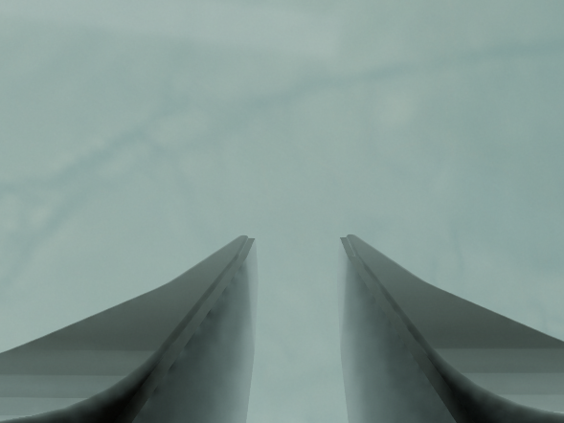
- how about point column 378, row 348, is it farther than 10 cm from the camera
(Y/N)
- N.
- Verify: point column 149, row 392 has smaller depth from the camera than point column 231, row 285. (Y/N)
- Y.
- Figure out whether point column 351, row 362 or point column 401, row 300 is nearer the camera. Tell me briefly.
- Point column 401, row 300 is nearer.
- Please determine how far apart point column 149, row 392 and point column 401, row 300 are. (in cm) Tell me briefly.
- Somewhere around 3 cm.
- For point column 107, row 414 and point column 364, row 387, which is farther from the camera? Tell me briefly.
- Probably point column 364, row 387.
- How far apart are point column 107, row 414 and point column 378, row 348 in real space, point to point? (in cm) Tell me briefly.
- approx 3 cm
